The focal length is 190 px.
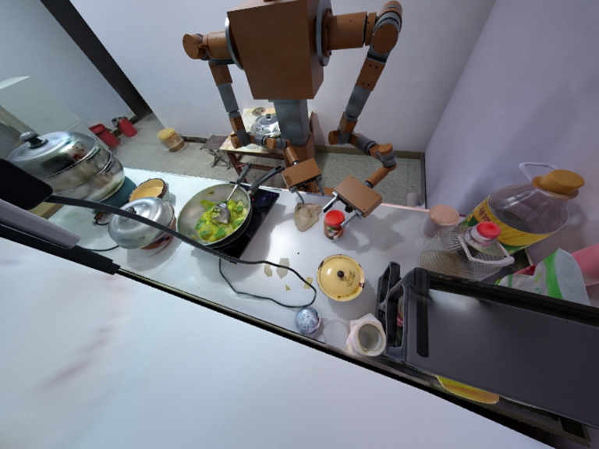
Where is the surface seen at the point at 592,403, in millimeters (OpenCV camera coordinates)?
(341, 209, 220)

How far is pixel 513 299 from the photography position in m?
0.31

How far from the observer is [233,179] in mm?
2276

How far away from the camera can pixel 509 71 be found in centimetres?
86.4

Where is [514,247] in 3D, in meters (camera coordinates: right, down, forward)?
(0.598, 0.064, 0.524)

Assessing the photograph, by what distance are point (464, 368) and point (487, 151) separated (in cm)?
109.8

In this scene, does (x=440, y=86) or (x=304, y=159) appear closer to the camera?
(x=304, y=159)

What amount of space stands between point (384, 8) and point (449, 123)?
125.6 centimetres

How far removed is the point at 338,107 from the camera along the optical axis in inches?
72.79

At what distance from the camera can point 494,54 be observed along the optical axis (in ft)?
3.34

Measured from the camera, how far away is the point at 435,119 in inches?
66.42

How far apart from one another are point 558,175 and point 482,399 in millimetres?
493

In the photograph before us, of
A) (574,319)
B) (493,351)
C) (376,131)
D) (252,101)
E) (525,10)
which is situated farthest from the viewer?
(252,101)

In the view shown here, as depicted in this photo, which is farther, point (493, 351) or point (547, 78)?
point (547, 78)

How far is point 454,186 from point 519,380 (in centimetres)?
124.3

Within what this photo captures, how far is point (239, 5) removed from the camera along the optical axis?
24.84 inches

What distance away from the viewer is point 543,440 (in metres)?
0.47
